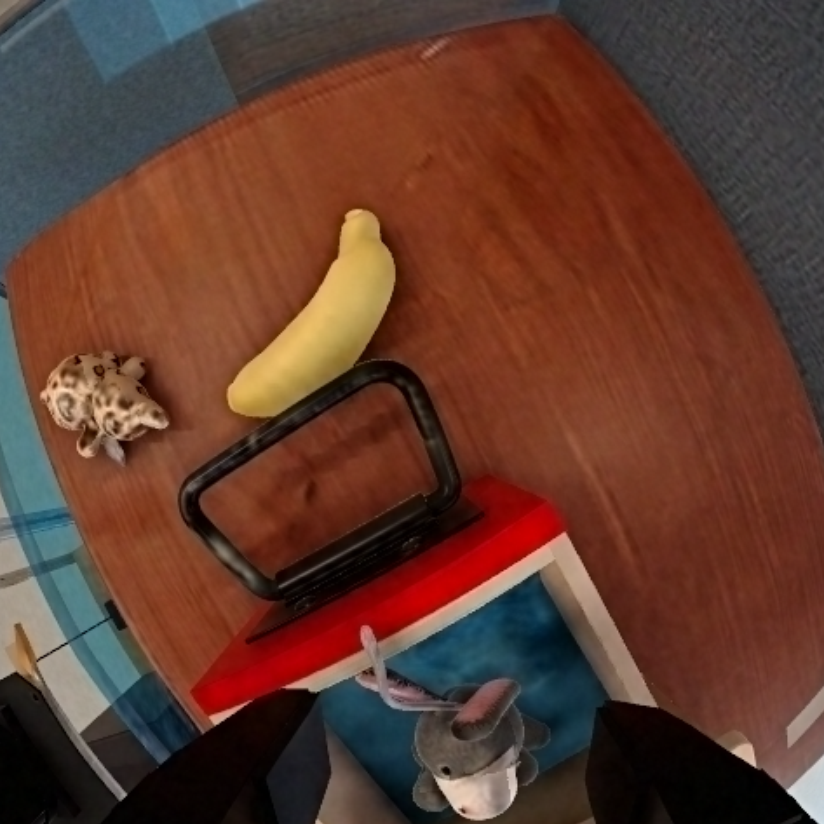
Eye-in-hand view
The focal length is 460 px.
What direction, left or right, puts the gripper in line with the yellow banana at (356, 319)?
left
What direction, left or right, puts the gripper in line with the drawer at (413, 567)?
left
What direction, left or right, puts the gripper in line with the spotted leopard plush at (107, 387)?
left
What direction, left or right, puts the gripper in line with pixel (772, 544)?
right
What direction, left or right, puts the gripper in line with pixel (793, 464)?
right
